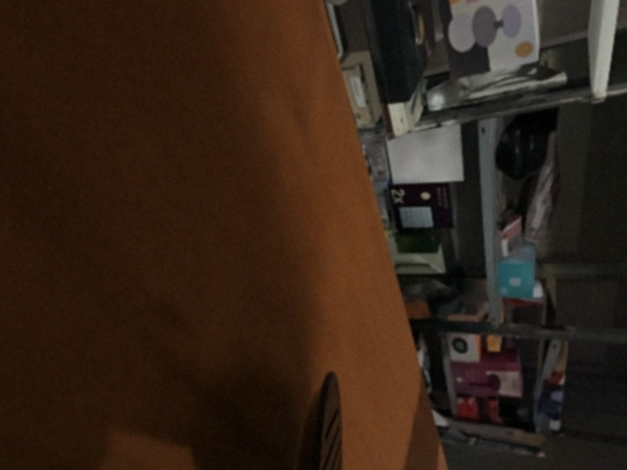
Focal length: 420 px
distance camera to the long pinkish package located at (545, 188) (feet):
5
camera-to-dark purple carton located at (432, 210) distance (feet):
5
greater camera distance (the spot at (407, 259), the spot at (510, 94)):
spot at (407, 259)
